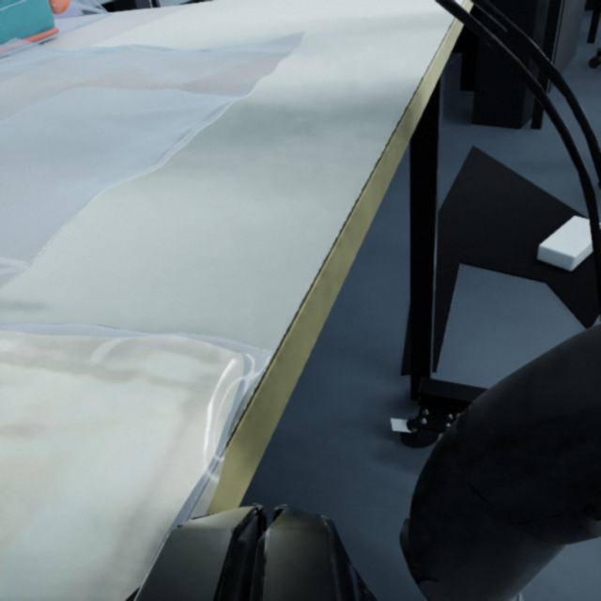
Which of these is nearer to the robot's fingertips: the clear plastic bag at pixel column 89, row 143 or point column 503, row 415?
clear plastic bag at pixel column 89, row 143
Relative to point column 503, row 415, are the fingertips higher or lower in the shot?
Lower
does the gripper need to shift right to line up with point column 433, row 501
Yep
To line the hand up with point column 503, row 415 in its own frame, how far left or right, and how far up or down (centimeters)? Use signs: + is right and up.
13.4, -5.3
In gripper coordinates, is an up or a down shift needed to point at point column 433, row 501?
down
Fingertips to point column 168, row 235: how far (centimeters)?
12.6
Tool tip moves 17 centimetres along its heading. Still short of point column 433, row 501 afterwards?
Yep
